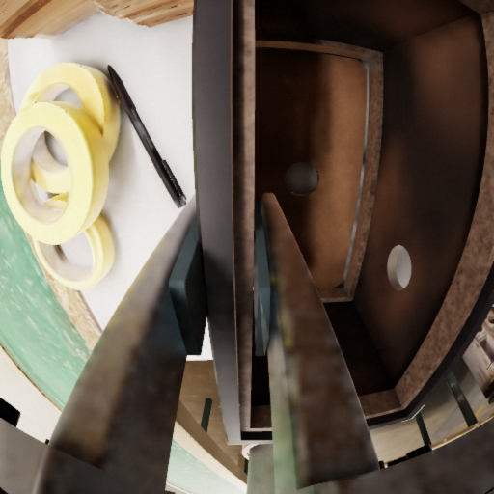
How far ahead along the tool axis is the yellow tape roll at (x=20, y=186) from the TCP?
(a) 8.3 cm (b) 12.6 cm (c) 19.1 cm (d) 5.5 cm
a
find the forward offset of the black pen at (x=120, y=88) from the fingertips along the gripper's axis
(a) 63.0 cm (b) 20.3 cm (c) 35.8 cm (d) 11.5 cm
d
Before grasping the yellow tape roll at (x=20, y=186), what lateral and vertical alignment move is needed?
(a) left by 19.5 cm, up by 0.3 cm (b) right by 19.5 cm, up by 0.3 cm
a
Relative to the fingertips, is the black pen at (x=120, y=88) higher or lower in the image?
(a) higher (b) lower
a
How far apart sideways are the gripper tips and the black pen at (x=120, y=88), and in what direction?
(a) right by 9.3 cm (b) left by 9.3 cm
b
